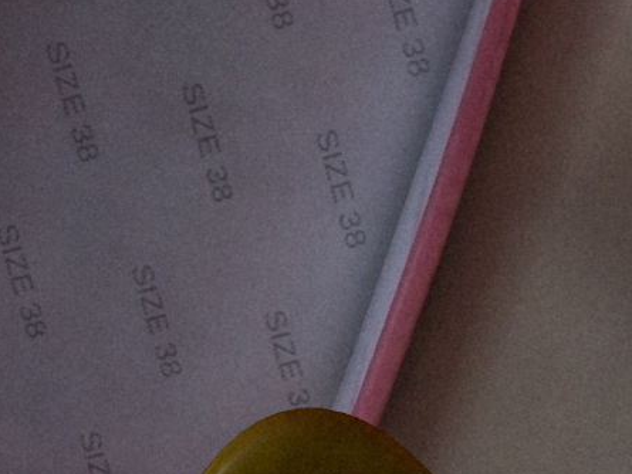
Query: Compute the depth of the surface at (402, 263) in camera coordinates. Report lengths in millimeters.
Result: around 174mm
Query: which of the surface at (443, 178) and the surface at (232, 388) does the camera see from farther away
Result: the surface at (232, 388)
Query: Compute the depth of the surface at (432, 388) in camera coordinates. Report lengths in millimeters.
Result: around 194mm
